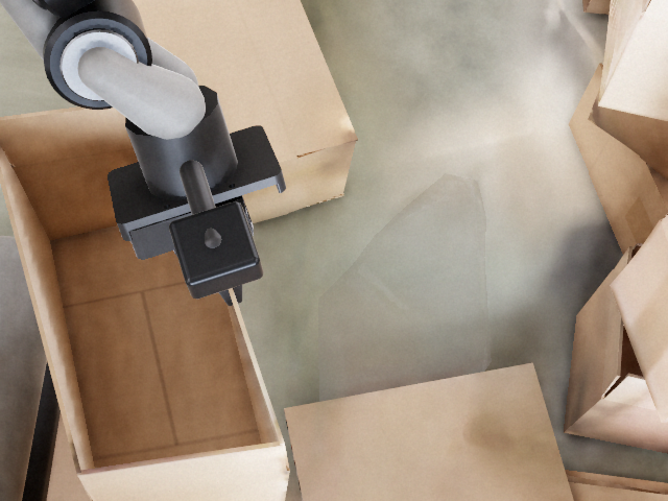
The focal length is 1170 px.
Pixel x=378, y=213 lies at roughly 49.3 in from the camera.
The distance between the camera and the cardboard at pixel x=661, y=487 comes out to 45.1 in.
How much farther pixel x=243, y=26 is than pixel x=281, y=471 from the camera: 16.5 in.
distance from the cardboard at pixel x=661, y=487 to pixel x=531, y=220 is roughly 12.2 in
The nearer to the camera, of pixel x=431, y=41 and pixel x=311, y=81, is pixel x=311, y=81.
